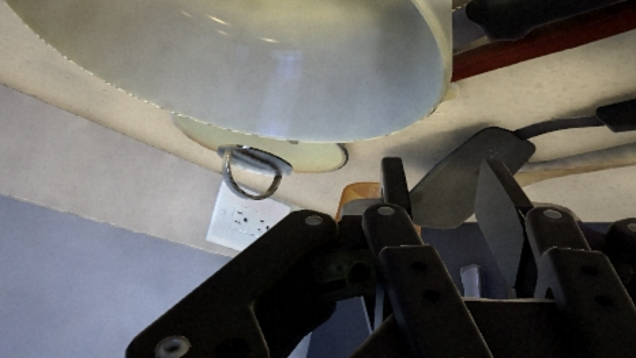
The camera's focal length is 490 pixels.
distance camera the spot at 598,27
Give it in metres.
It's 0.219 m away.

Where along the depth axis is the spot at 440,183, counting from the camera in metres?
The camera is 0.389 m from the spot at 440,183.

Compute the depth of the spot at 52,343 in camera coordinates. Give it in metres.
Roughly 0.528 m from the viewpoint.

